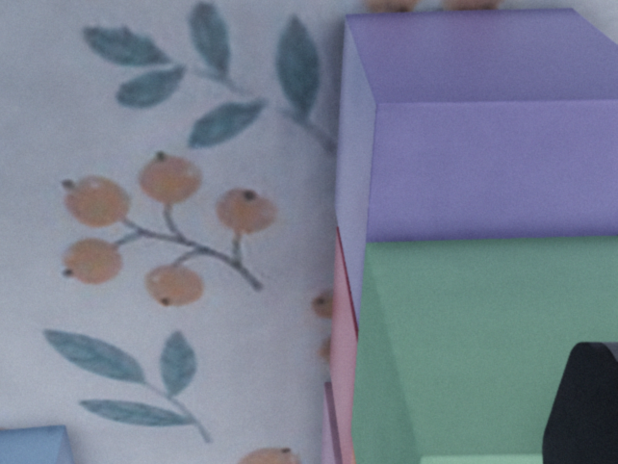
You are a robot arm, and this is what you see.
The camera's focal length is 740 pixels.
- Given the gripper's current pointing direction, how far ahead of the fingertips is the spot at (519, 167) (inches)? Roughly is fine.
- 4 inches
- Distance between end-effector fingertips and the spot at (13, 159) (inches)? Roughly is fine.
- 7 inches
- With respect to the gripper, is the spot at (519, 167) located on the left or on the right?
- right
